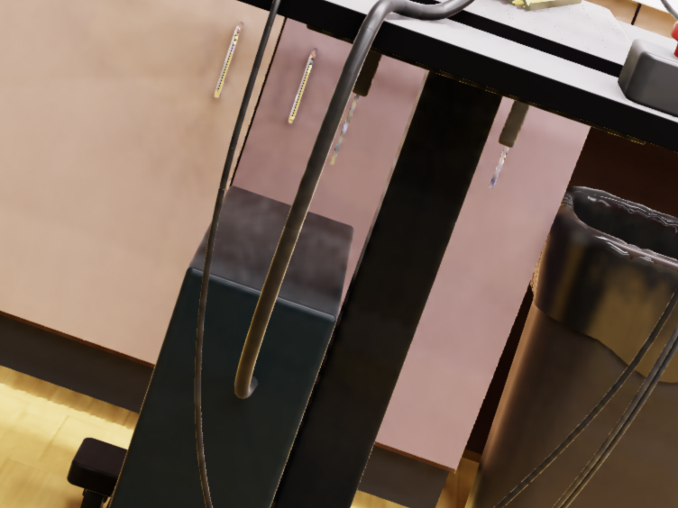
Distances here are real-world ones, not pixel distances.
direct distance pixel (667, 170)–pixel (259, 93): 0.7 metres.
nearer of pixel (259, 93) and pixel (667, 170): Pixel (259, 93).
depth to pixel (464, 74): 1.5 metres.
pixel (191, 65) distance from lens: 2.3 metres.
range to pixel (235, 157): 2.4 metres.
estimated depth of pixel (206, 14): 2.3 metres.
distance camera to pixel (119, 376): 2.6 metres.
